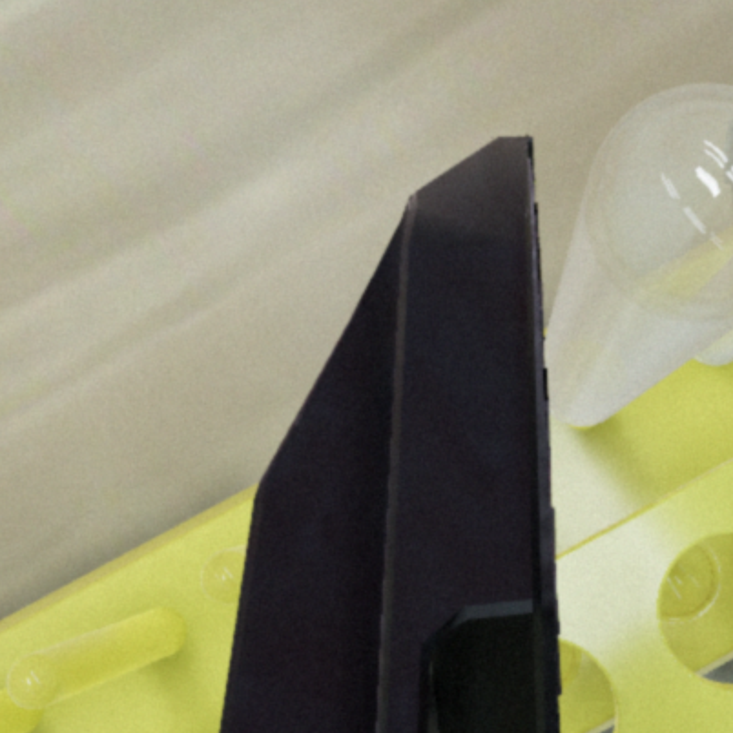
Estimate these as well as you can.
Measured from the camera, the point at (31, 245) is 30.6 cm away.
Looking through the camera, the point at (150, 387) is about 30.0 cm away.
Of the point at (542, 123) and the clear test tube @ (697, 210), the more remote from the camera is the point at (542, 123).
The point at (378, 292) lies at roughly 8.3 cm from the camera.
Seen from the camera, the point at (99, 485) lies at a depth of 29.9 cm.
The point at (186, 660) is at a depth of 27.8 cm.
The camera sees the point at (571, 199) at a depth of 29.3 cm.
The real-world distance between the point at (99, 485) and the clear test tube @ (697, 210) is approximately 24.4 cm.
